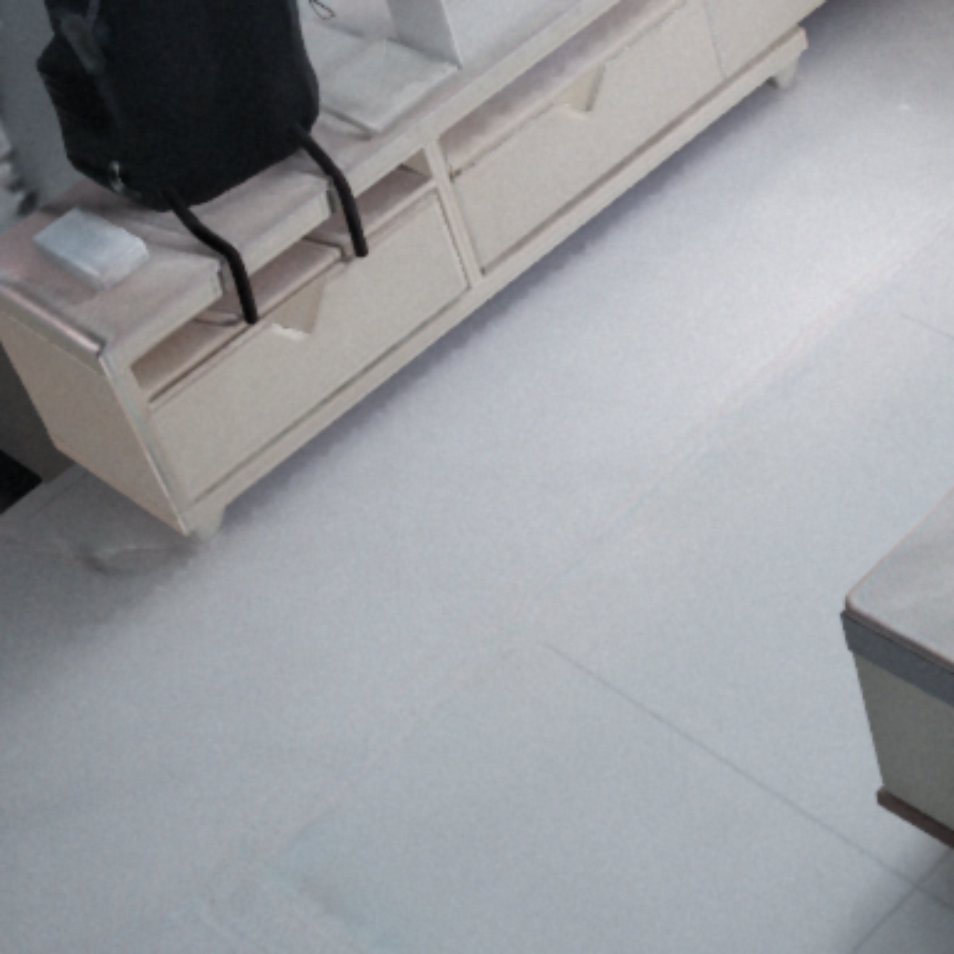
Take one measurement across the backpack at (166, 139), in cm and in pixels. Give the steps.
Real size ≈ 37.3 cm
Opposite edges: (74, 165), (318, 98)
Size in pixels = √((318 − 74)² + (165 − 98)²) = 253 px
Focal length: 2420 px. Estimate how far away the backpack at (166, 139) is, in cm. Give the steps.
Distance from the camera = focal length × real size ÷ size in pixels = 2420 × 37.3 ÷ 253 = 356.8 cm
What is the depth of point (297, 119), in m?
3.570
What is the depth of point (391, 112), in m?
3.620
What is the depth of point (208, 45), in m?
3.425
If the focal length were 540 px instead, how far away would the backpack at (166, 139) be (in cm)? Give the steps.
Distance from the camera = focal length × real size ÷ size in pixels = 540 × 37.3 ÷ 253 = 79.6 cm
